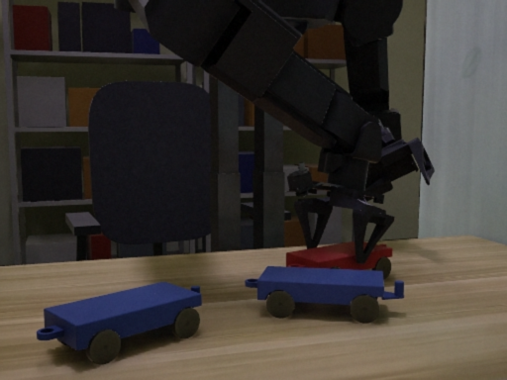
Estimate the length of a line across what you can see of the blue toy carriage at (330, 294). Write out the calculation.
Actual span ≈ 17.4 cm
Edges: (257, 291), (402, 298)
Span in pixels = √((402 − 257)² + (298 − 291)²) = 145 px
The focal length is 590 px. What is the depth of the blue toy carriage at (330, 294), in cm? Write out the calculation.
Distance = focal length × actual span / span in pixels = 590 × 17.4 / 145 = 70.8 cm
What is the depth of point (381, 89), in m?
1.255
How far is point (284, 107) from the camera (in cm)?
76.1
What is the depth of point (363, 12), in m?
1.082
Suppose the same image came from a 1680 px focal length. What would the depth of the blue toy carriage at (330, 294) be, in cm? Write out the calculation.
Distance = focal length × actual span / span in pixels = 1680 × 17.4 / 145 = 201.6 cm
